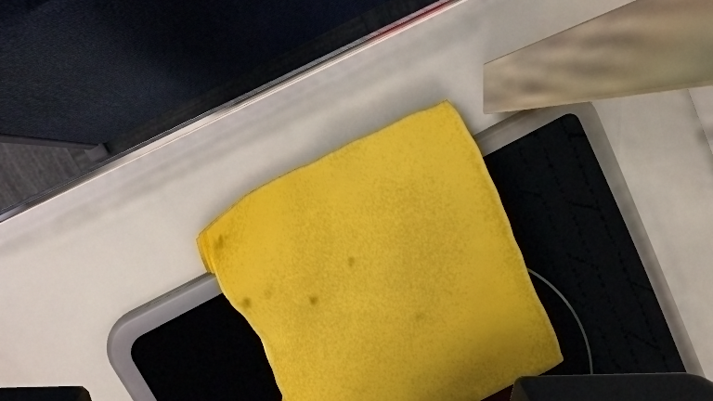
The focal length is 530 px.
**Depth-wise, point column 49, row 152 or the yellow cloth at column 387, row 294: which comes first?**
yellow cloth at column 387, row 294

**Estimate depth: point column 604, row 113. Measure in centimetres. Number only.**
19.8

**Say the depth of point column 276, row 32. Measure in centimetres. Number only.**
69.4

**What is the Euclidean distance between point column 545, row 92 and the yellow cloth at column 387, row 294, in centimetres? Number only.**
8.4

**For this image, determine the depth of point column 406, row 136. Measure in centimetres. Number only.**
17.9

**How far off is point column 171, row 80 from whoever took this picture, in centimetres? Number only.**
66.9

